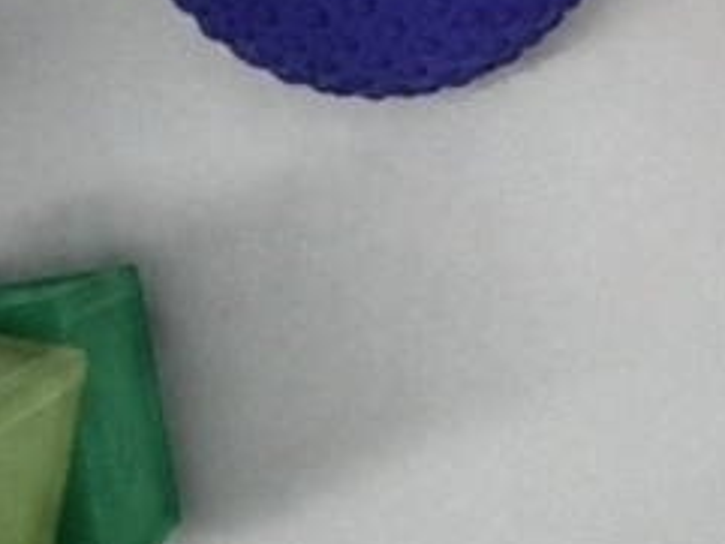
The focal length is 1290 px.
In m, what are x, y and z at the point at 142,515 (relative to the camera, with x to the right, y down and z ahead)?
(-0.041, 0.045, 0.249)

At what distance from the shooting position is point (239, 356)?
26.7cm

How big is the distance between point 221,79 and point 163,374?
6.1cm

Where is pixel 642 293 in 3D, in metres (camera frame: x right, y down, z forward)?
(0.057, 0.004, 0.258)

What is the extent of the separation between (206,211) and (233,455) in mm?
50

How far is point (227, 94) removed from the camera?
10.28 inches

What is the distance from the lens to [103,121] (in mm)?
264

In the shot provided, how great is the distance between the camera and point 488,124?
10.12 inches

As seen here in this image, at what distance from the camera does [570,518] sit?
265 millimetres

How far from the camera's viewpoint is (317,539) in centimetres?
27.0

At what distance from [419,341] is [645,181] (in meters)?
0.06

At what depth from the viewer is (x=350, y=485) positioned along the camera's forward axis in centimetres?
26.8

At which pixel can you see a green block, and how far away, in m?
(121, 380), 0.248 m

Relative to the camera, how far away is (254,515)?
0.887 ft

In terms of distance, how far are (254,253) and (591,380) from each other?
0.07 metres
